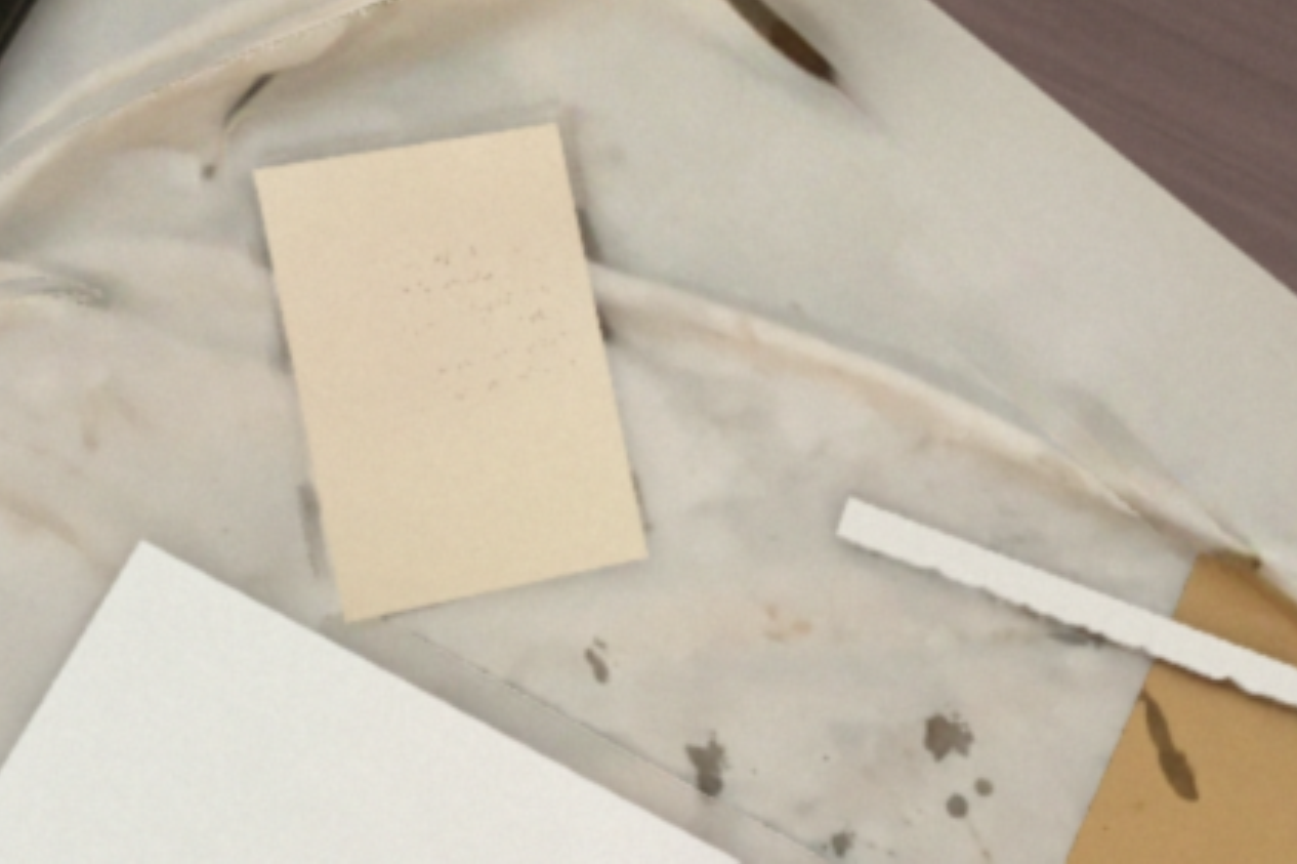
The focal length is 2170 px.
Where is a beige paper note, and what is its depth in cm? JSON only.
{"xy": [431, 339], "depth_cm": 103.7}
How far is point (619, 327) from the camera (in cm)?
104.5
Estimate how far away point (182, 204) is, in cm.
106.6
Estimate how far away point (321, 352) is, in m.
1.03
